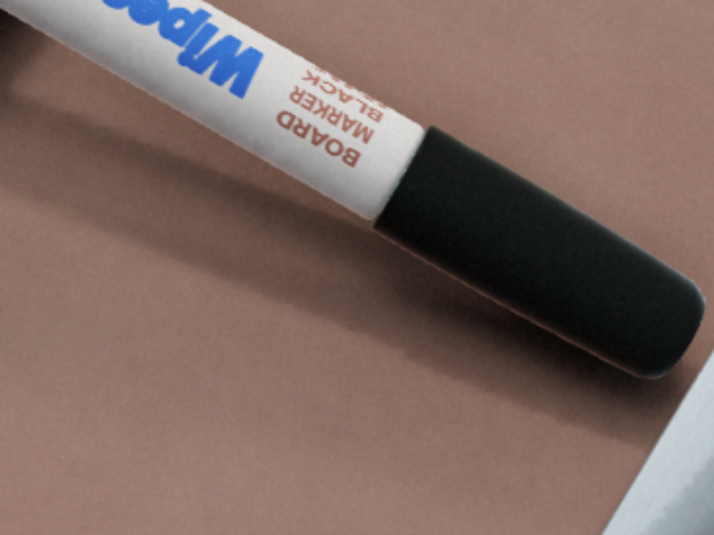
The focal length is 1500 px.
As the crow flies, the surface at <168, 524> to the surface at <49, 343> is 29 mm.
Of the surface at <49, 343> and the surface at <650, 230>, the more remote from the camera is the surface at <650, 230>.
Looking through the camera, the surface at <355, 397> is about 198 mm away.
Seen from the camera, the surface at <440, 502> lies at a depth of 192 mm.
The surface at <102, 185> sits 208 mm from the camera.
